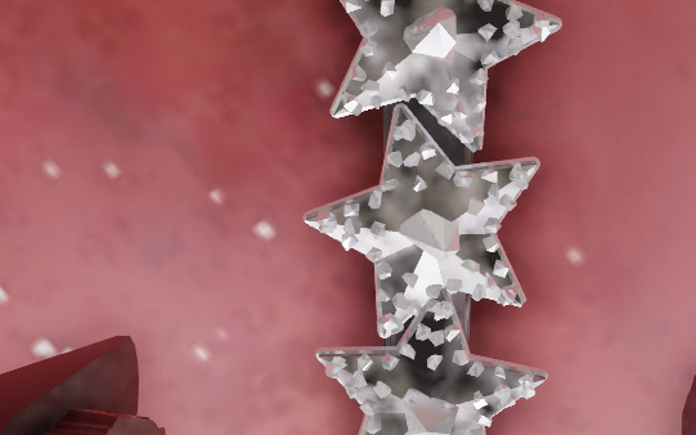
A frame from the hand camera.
**Tell me the distance between the camera and the silver star hair clip at pixel 417,386. (Unit: inches) Round it.**
4 in, roughly.

**Depth to the point at 458,223, please. (Unit: inches) Round it.**
Approximately 4 in.

**How far from the camera would you say the point at 94,433 is, in inches? Round it.**
Close to 3 in.

**please estimate depth for the point at 470,59
(Unit: inches) Round it.**
It's roughly 4 in from the lens.

**Camera distance of the point at 371,219, in inches? Round it.**
Roughly 4 in.

**Compute the depth of the point at 399,183 in camera coordinates. (Unit: inches) Round it.**
Roughly 4 in.

